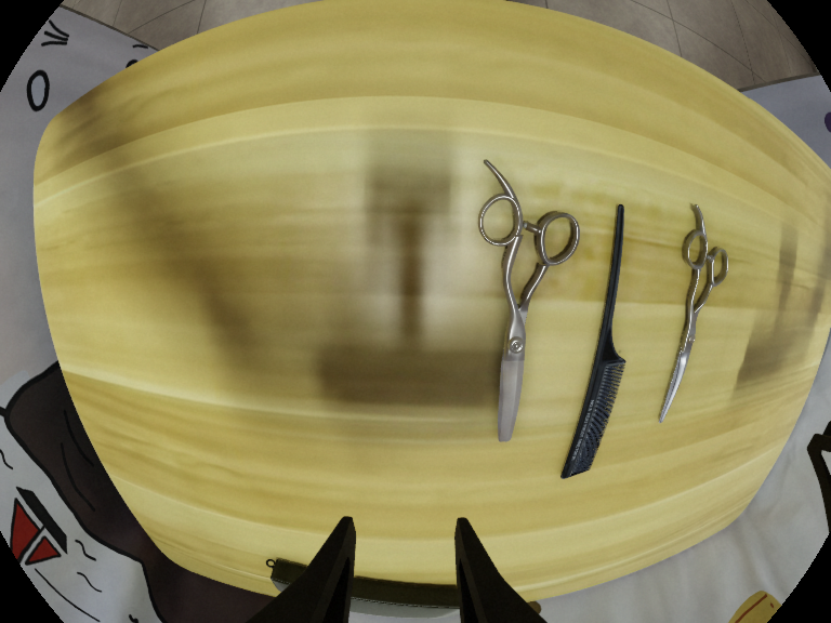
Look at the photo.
(1) Q: how far are the fingertips from the silver scissors at (x=513, y=359) in m?
Solution: 0.11
(2) How far past the fingertips, in the pointing direction, is the black tail comb in m?
Solution: 0.09
(3) Looking at the image, how far left or right of the fingertips is point (x=189, y=283) in m?
Solution: 0.14 to the left
(4) Distance between end-effector fingertips and point (x=518, y=23) in m?
Solution: 0.25
(5) State the up/down offset of point (x=207, y=115) from the gripper's pointing line in the end effector's frame. (Unit: m)
Solution: 0.17 up
